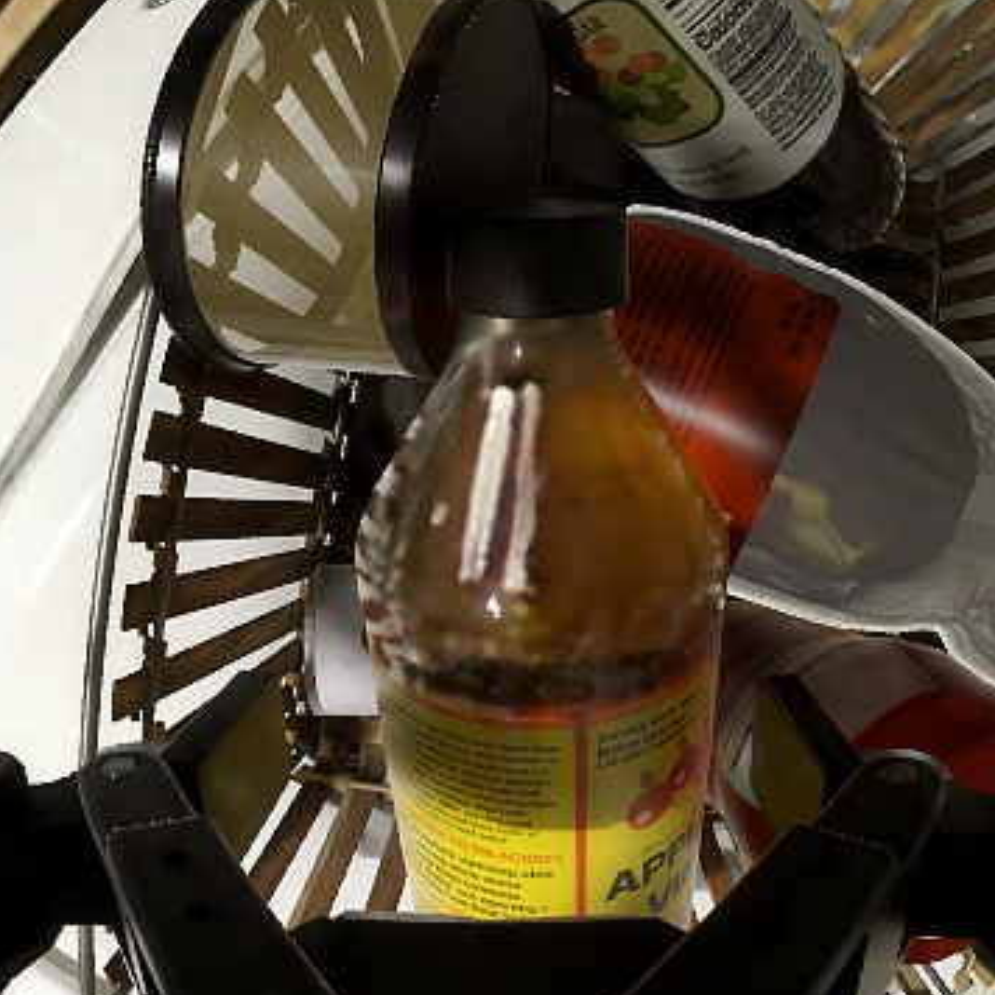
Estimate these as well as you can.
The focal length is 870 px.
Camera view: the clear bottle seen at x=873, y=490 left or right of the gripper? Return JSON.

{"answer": "right"}

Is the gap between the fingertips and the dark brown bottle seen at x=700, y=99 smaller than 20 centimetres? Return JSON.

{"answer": true}

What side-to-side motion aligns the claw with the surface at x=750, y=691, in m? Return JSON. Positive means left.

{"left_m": -0.055}

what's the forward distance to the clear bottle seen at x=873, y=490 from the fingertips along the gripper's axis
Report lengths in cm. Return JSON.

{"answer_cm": 2.7}

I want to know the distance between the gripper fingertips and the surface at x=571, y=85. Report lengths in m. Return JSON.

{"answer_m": 0.137}

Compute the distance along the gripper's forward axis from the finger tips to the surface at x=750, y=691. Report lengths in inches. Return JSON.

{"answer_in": 2.2}

